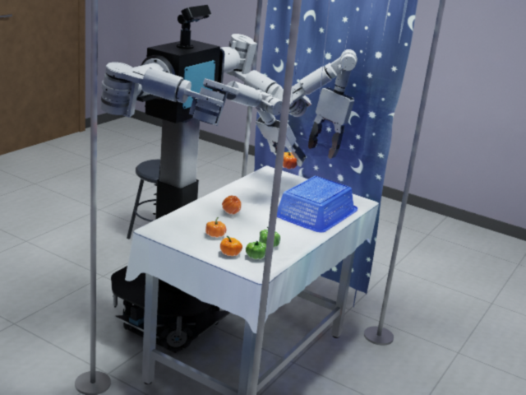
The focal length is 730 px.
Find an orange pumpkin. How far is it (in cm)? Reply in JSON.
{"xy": [228, 243], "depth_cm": 270.5}
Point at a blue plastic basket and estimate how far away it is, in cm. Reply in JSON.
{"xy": [303, 190], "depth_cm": 310.8}
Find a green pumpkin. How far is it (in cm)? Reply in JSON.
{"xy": [251, 251], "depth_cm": 270.4}
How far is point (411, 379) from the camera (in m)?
3.36
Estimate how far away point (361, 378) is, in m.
3.34
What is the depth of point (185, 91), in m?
2.63
